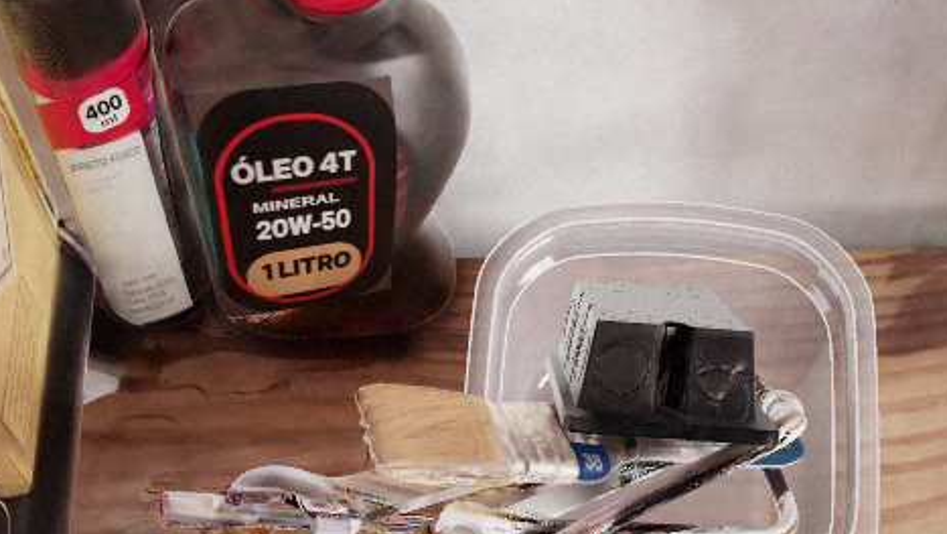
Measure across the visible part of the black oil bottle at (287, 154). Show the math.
Physical size ~ 11.6 cm
Opposite edges: (178, 154), (462, 154)
Size in pixels = 462 - 178 = 284 px
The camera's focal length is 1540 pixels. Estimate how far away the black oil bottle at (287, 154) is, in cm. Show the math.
Distance from the camera = focal length * physical size / size in pixels = 1540 * 11.6 / 284 = 62.9 cm
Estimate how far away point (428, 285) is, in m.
0.72
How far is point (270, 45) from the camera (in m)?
0.58
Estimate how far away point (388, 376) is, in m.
0.74
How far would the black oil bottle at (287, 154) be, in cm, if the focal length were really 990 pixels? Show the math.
Distance from the camera = focal length * physical size / size in pixels = 990 * 11.6 / 284 = 40.4 cm
